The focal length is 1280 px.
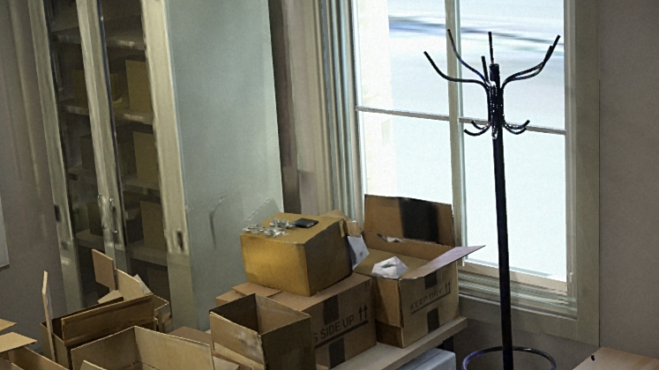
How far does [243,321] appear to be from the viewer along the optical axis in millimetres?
4092

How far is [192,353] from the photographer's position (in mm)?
3778

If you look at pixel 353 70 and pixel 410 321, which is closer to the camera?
pixel 410 321

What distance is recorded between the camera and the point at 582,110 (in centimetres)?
419.2

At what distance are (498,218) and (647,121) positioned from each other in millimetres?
574

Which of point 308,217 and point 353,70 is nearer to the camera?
point 308,217

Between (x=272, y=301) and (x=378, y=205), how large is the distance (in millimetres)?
886

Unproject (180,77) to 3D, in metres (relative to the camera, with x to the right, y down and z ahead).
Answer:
(-0.524, -0.377, 4.507)

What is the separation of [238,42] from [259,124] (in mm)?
337

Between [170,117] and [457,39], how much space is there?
3.454 ft

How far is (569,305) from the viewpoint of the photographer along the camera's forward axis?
14.675 ft

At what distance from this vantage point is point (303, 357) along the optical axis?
12.937 ft

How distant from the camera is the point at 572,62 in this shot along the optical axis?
4.255m

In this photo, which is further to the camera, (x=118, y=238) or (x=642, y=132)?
(x=118, y=238)

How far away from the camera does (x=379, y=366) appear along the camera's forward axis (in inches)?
171.12

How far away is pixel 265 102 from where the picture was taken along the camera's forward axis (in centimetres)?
487.2

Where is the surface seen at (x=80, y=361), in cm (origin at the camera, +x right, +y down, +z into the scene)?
(-73.6, 52.3, 379.6)
